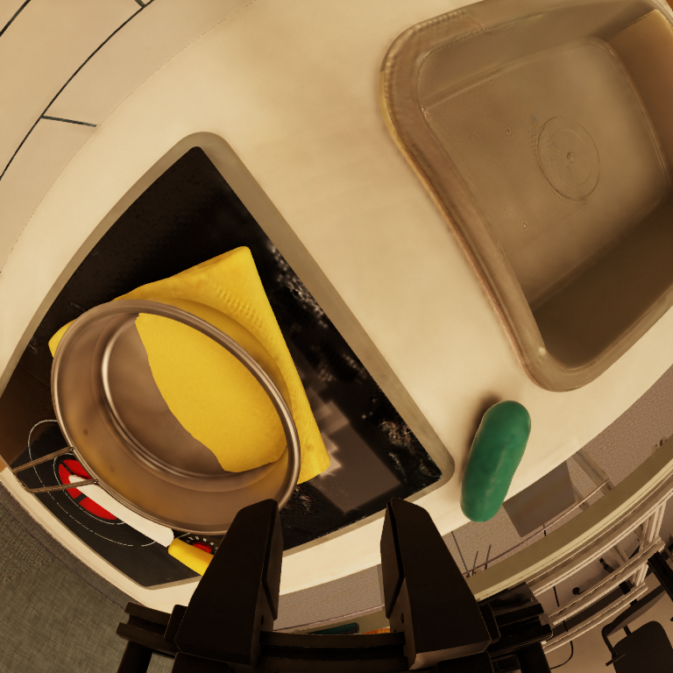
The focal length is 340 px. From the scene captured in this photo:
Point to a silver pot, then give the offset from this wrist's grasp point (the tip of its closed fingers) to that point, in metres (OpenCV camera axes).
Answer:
[178, 486], offset (-0.073, 0.014, 0.041)

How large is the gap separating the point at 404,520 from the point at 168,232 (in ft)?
0.403

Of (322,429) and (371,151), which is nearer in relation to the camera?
(371,151)

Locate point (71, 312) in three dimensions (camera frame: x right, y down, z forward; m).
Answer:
(-0.120, -0.011, 0.119)

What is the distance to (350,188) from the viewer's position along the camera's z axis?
0.112 m

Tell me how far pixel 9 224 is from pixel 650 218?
1.297 ft

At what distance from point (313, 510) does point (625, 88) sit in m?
0.361

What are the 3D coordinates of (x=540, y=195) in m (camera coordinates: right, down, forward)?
(0.125, -0.086, 0.168)

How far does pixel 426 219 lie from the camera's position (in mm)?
116

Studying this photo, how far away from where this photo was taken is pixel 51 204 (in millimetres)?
106

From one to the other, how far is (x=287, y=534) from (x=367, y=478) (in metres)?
0.061

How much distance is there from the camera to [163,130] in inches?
3.97

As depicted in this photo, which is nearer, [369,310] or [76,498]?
[369,310]

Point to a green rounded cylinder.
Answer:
[509, 420]

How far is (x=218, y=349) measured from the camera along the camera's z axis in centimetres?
11.7

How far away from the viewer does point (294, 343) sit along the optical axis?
4.96 inches

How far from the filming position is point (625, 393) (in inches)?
5.73

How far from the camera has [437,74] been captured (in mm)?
116

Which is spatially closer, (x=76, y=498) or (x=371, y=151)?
(x=371, y=151)
